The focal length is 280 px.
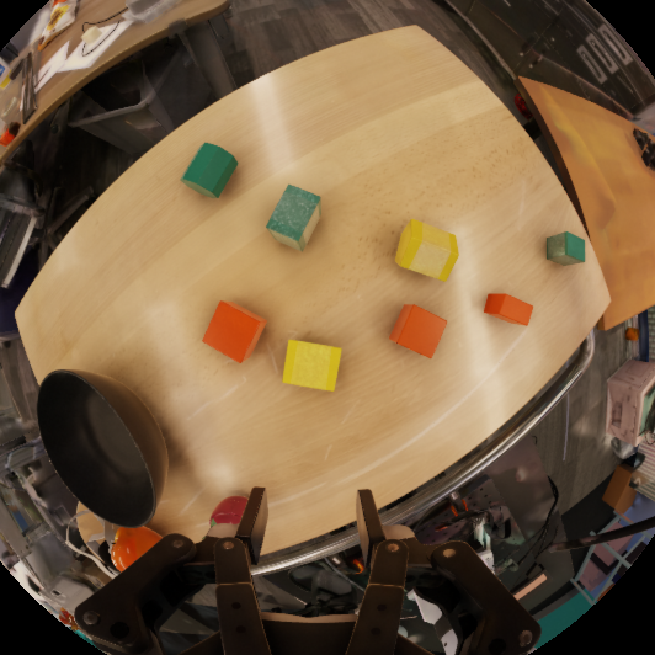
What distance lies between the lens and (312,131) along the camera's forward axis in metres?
0.216

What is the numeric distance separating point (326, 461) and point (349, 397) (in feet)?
0.221

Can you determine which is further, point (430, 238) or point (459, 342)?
point (459, 342)

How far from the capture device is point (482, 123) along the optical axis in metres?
0.215

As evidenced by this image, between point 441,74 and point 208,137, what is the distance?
272 mm

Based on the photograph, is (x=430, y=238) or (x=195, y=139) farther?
(x=195, y=139)

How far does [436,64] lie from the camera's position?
20.7 centimetres

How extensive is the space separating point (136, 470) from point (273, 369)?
213mm

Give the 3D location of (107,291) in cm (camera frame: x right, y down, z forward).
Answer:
(-22.7, -3.3, 22.6)

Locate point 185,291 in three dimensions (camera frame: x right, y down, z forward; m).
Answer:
(-0.127, -0.031, 0.227)

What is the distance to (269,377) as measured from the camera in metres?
0.234

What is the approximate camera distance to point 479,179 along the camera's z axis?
0.221m

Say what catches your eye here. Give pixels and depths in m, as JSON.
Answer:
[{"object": "green block", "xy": [202, 176], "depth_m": 0.184}, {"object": "black bowl", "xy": [106, 420], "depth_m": 0.234}, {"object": "yellow block", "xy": [313, 362], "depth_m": 0.200}, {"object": "red block", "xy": [230, 326], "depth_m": 0.202}]

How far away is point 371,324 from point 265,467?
16.6 centimetres

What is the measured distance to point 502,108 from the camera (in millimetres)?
212

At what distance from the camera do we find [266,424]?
0.237 metres

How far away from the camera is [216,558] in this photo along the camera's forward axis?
7.1 cm
